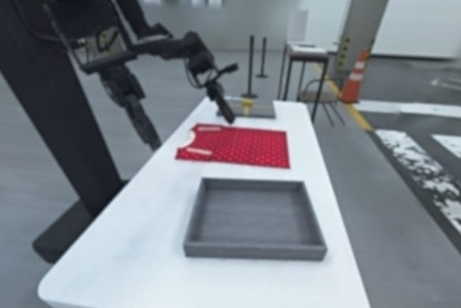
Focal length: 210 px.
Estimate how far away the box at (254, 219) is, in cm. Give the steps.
True size ≈ 28.6 cm
Endpoints: (189, 217), (318, 221)
Size in pixels = √((318 - 189)² + (221 - 217)²) = 129 px
Distance from the camera = focal length · true size / size in pixels = 210 · 28.6 / 129 = 46.6 cm
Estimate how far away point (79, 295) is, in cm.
36.6
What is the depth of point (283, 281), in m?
0.398
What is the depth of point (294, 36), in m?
2.239
